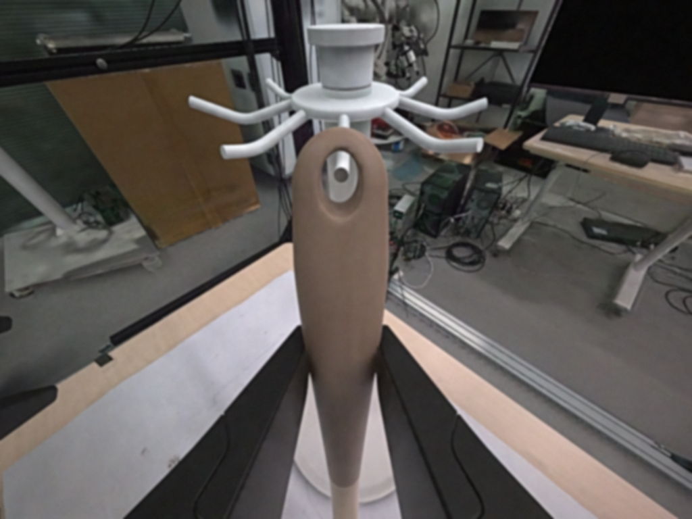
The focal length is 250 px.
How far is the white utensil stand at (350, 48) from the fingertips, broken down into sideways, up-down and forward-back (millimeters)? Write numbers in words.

Right: four millimetres; up: eighty-four millimetres; forward: thirty-five millimetres

